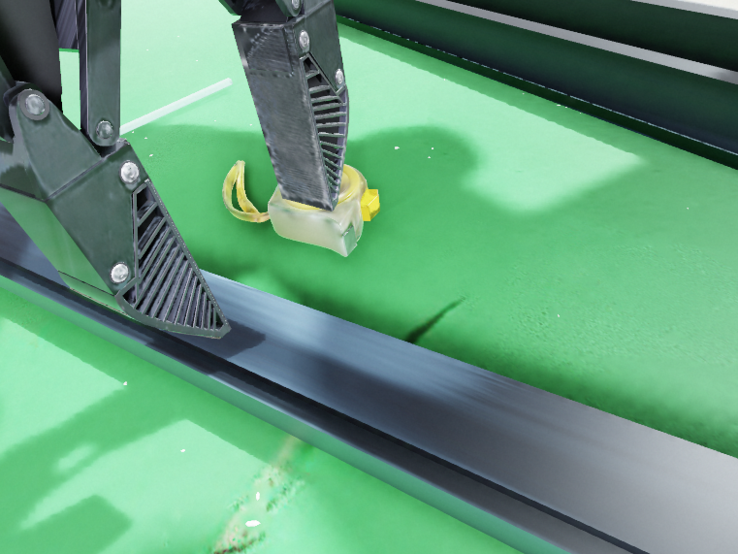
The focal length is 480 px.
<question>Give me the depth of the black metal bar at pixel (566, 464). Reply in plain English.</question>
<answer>The black metal bar at pixel (566, 464) is at a depth of 16.9 cm.</answer>
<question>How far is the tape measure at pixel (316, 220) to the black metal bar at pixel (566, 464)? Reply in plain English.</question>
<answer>The direct distance between the tape measure at pixel (316, 220) and the black metal bar at pixel (566, 464) works out to 18.6 cm.</answer>
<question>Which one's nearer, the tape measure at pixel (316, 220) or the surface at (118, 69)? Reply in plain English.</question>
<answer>Depth-wise, of the tape measure at pixel (316, 220) and the surface at (118, 69), the nearer is the surface at (118, 69).</answer>
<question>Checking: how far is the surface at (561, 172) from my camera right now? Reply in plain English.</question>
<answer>The distance between the lens and the surface at (561, 172) is 33.4 cm.</answer>
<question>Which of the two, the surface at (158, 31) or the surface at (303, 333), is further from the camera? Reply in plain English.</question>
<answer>Of the pair the surface at (158, 31) and the surface at (303, 333), the one farther out is the surface at (158, 31).</answer>
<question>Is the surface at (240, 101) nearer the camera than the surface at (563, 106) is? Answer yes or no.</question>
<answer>No.</answer>
